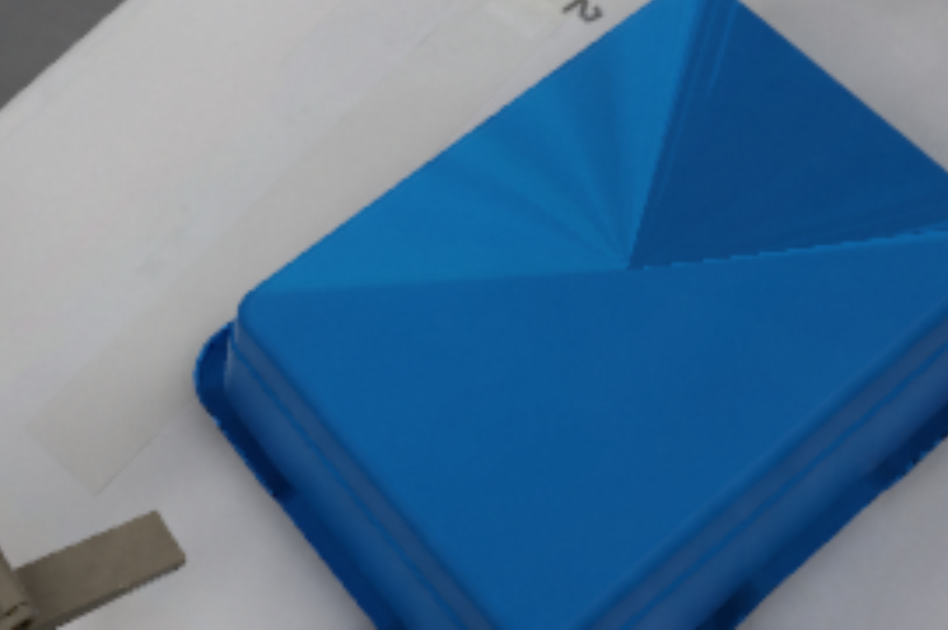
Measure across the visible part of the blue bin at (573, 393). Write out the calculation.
Physical size ≈ 30.1 cm
Edge pixels: (339, 583), (898, 132)
Size in the image = √((898 - 339)² + (583 - 132)²) = 718 px
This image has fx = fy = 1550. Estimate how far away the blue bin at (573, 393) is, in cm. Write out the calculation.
Distance from the camera = focal length × physical size / size in the image = 1550 × 30.1 / 718 = 65.0 cm
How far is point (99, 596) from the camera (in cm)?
48.2
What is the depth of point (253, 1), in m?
0.82
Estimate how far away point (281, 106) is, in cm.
78.5
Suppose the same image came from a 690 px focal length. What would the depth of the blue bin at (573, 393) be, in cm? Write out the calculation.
Distance from the camera = focal length × physical size / size in the image = 690 × 30.1 / 718 = 28.9 cm
